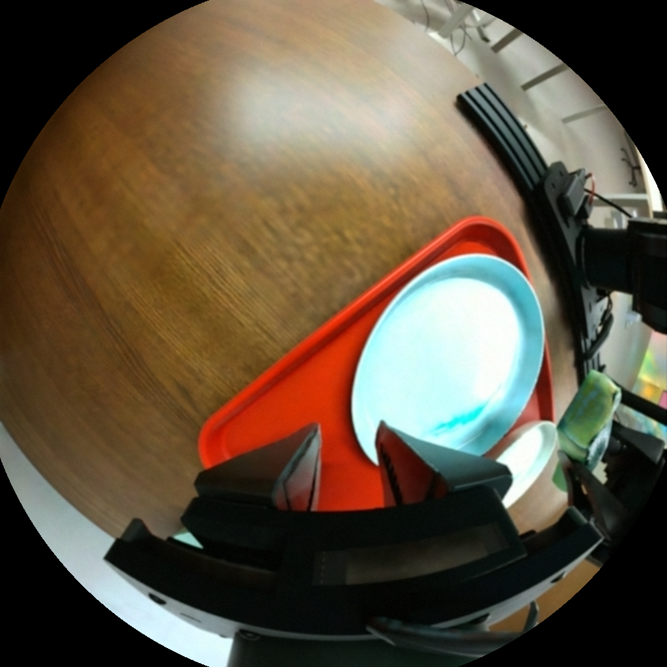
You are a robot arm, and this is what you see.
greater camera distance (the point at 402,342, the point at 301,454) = point at 402,342
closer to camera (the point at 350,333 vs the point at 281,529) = point at 281,529
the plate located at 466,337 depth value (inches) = 6.6
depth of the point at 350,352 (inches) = 6.3
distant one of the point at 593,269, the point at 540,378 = point at 540,378
